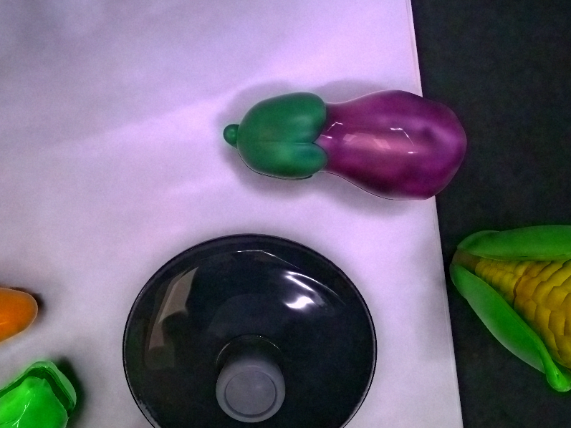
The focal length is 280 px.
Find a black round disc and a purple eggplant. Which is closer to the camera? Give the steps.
Black round disc: at (223, 337), depth ≈ 11.9 cm
Purple eggplant: at (414, 158), depth ≈ 8.5 cm
Depths: 8.5 < 11.9
Answer: purple eggplant
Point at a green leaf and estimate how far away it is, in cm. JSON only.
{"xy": [496, 308], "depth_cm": 9.5}
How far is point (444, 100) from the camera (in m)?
0.122
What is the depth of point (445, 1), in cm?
11.5
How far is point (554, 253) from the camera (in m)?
0.085
